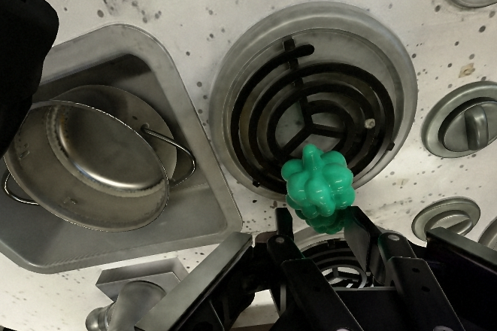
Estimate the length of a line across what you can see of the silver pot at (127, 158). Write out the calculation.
Real size ~ 13.6 cm
Edges: (75, 224), (127, 91)
Size in the image = sqrt((127 - 75)**2 + (224 - 91)**2) = 143 px
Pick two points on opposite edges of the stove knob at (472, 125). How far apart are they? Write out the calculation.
Real size ~ 3.0 cm
Edges: (455, 108), (489, 141)
Size in the image = sqrt((489 - 455)**2 + (141 - 108)**2) = 47 px
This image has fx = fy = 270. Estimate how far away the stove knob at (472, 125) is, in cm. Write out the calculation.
Depth = focal length * real size / size in the image = 270 * 3.0 / 47 = 17.2 cm
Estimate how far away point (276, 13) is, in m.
0.145
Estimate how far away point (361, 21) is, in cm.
14.0
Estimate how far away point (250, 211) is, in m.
0.240
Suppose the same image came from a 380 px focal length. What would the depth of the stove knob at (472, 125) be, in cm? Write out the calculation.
Depth = focal length * real size / size in the image = 380 * 3.0 / 47 = 24.3 cm
